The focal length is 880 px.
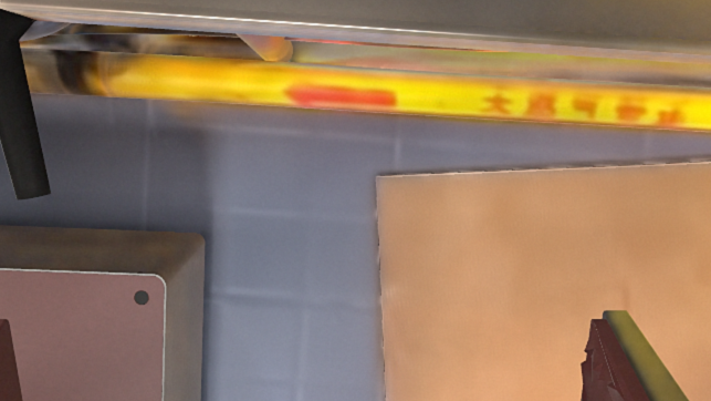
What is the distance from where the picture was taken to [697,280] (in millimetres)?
1089

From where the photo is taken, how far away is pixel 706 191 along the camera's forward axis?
3.536ft

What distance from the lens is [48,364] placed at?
750 millimetres

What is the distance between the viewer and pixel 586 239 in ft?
3.54

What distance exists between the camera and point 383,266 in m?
1.07

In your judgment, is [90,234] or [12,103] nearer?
[12,103]

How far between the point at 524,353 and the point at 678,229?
241mm

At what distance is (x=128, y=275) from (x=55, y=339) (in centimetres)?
8.4

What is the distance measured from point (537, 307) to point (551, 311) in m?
0.02

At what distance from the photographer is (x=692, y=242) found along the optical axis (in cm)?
108.4

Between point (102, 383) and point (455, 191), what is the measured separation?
489 mm

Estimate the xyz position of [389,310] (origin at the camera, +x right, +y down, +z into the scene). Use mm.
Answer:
(42, 135, 1077)

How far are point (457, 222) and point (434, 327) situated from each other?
13.2 centimetres

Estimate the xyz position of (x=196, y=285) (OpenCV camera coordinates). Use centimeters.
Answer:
(-17.0, 9.0, 93.8)

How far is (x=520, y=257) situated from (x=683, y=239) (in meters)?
0.20

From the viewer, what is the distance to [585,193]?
3.517 feet

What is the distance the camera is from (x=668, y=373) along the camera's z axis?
115 millimetres

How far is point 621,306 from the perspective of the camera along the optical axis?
1.09 m

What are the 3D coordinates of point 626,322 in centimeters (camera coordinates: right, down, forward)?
(3.9, 1.8, 12.7)
